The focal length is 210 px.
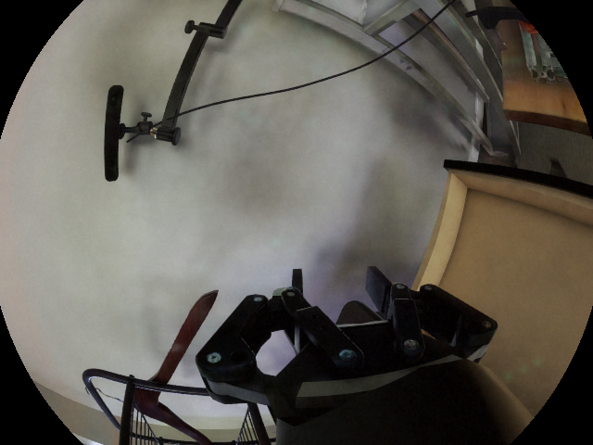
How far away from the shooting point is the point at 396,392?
30 mm

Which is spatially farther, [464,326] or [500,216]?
[500,216]

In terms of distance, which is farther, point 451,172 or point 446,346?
point 451,172

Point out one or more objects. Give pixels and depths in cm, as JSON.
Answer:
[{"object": "black shoe rack", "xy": [134, 383], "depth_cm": 16.5}, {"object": "wooden hanger", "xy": [167, 366], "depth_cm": 19.8}]

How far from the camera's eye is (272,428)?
822 mm

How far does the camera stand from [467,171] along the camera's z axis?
209 mm

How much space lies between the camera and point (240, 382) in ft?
0.202

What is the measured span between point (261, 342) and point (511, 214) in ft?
1.112

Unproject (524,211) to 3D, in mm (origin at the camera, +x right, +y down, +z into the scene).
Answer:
(310, -14, 167)

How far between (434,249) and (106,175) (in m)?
0.542

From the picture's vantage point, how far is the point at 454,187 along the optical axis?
242 millimetres

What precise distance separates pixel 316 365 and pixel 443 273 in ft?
1.037

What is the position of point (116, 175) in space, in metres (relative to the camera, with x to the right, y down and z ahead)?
(-0.325, -0.084, 0.279)

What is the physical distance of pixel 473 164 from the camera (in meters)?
0.197

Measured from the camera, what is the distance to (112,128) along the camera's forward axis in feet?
0.760

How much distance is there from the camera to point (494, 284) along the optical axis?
0.641 ft

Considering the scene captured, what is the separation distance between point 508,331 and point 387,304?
0.243 m

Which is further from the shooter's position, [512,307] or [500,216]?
[500,216]
